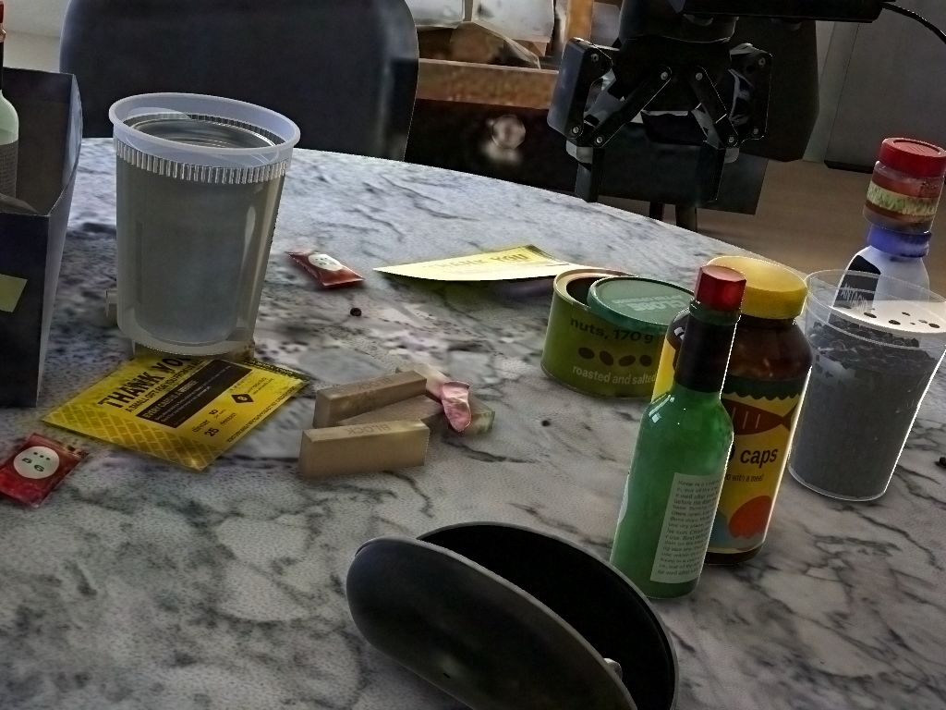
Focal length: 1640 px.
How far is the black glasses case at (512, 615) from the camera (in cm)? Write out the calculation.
Physical size ~ 13.9 cm
Opposite edges: (352, 615), (659, 615)
Apparent size = 659 - 352 = 307 px
Depth = focal length * physical size / apparent size = 1640 * 13.9 / 307 = 74.3 cm
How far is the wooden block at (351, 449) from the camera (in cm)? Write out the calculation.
Physical size ~ 7.7 cm
Opposite edges: (299, 455), (427, 442)
Apparent size = sqrt((427 - 299)**2 + (455 - 442)**2) = 129 px
Depth = focal length * physical size / apparent size = 1640 * 7.7 / 129 = 97.9 cm
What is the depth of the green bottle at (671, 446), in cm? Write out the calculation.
Physical size ~ 4.8 cm
Opposite edges: (636, 438), (728, 460)
Apparent size = sqrt((728 - 636)**2 + (460 - 438)**2) = 95 px
Depth = focal length * physical size / apparent size = 1640 * 4.8 / 95 = 82.9 cm
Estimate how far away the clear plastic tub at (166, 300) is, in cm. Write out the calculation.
Physical size ~ 17.0 cm
Opposite edges: (204, 95), (204, 354)
Apparent size = 354 - 95 = 259 px
Depth = focal length * physical size / apparent size = 1640 * 17.0 / 259 = 107.6 cm
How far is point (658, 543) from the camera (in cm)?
84.8
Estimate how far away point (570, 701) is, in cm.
67.9
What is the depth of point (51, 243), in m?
0.924
